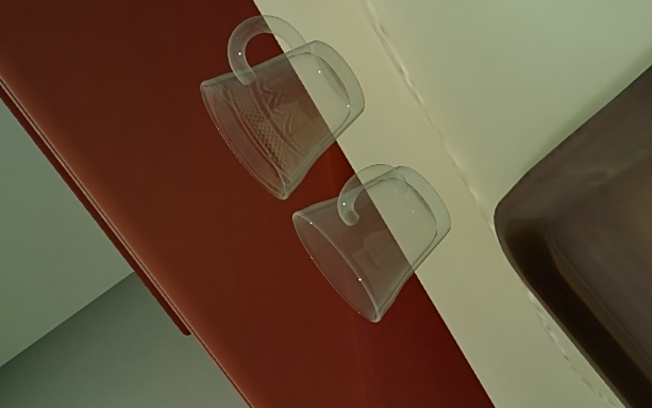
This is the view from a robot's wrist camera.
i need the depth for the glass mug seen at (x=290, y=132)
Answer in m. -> 0.459m
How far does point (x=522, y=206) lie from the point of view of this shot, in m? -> 0.357m
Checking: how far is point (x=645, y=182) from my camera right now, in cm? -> 29.8cm
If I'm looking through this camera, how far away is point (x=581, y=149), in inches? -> 11.3in
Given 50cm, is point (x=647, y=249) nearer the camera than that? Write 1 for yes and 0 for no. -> 1
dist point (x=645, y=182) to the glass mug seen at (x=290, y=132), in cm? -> 21.8cm
